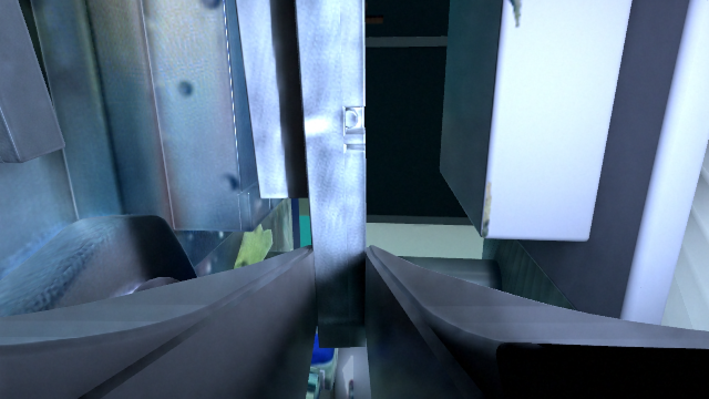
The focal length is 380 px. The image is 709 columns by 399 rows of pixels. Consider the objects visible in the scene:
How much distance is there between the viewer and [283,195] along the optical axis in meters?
0.079

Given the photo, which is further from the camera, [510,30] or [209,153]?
[209,153]

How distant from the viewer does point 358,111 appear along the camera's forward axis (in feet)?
0.244

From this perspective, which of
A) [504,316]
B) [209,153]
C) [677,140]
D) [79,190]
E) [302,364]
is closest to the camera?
[504,316]

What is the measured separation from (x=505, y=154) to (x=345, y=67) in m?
0.089

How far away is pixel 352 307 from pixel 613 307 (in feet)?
0.315

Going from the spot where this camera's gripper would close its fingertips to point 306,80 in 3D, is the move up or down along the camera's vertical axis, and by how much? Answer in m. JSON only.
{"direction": "up", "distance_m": 0.036}

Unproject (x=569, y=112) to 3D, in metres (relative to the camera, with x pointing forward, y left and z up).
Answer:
(0.130, -0.073, 0.030)

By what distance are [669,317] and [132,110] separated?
18.4 cm

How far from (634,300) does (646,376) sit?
0.117 metres

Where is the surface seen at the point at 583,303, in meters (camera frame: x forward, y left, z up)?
(0.146, -0.087, -0.040)

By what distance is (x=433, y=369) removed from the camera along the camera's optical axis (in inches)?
0.89

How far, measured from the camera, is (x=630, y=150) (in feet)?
0.393

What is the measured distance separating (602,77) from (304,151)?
0.359 ft

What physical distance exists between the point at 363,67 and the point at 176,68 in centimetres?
10.1

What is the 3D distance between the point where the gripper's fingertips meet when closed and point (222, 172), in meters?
0.076

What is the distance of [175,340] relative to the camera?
0.024 m

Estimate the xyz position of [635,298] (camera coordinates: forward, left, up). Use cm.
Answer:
(11.9, -8.7, -3.1)

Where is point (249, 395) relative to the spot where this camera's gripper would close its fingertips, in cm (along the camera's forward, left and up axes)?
(-5.6, 0.7, -0.5)

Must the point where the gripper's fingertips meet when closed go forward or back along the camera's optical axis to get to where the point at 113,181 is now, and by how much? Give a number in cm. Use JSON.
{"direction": "forward", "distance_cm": 2.9}

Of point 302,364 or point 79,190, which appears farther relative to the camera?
point 79,190

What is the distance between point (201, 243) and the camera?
0.180m

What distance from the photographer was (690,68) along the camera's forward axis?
10.0 cm

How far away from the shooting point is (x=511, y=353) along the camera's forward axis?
32mm

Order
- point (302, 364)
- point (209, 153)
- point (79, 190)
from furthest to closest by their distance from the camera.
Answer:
point (209, 153) → point (79, 190) → point (302, 364)

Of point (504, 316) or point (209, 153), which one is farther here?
point (209, 153)

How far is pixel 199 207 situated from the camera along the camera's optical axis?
15.3 centimetres
